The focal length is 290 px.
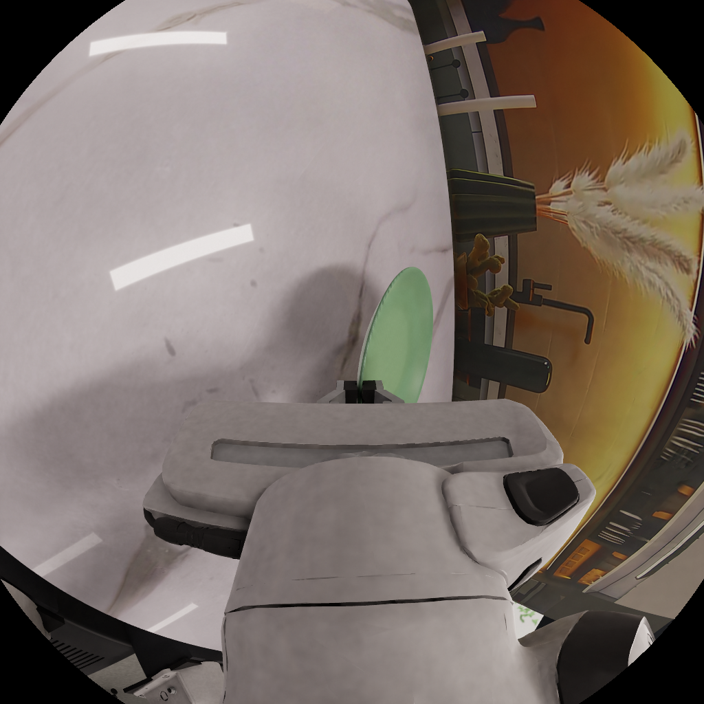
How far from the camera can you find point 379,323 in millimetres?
245

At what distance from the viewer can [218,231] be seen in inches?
7.91

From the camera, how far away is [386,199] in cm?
32.7

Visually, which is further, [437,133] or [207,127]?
[437,133]

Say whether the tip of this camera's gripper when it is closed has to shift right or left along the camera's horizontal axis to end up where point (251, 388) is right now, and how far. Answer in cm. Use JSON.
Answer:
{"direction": "left", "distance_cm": 10.1}

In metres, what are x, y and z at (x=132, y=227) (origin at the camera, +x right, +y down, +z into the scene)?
(-0.157, -0.089, 0.150)

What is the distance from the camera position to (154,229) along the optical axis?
16.4 centimetres

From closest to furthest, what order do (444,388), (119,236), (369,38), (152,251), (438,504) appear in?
(438,504), (119,236), (152,251), (369,38), (444,388)

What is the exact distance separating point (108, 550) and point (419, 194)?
588mm

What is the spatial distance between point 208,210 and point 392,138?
0.263 m

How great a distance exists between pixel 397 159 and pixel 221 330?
0.309 m

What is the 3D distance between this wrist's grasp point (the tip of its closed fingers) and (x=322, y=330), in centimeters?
11.6

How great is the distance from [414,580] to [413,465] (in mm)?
38

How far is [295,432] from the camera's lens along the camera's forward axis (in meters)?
0.133

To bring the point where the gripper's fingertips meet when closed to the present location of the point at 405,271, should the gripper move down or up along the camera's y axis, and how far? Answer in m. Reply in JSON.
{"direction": "up", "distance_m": 0.093}

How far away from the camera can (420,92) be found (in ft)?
1.036

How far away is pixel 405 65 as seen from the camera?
10.94 inches

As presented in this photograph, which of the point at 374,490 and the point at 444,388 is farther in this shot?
the point at 444,388

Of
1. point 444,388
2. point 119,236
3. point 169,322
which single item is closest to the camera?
point 119,236

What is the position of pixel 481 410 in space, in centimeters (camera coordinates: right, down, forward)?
(7.2, 3.2, 14.8)

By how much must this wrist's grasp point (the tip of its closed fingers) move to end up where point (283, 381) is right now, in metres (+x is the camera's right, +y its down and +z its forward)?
(-0.076, 0.003, 0.076)

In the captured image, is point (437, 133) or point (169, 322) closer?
point (169, 322)

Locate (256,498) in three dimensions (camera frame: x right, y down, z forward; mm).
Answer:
(-36, 55, 95)

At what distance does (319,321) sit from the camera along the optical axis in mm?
304

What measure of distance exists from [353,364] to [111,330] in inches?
10.72

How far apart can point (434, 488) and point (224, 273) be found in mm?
218

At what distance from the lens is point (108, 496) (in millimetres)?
169
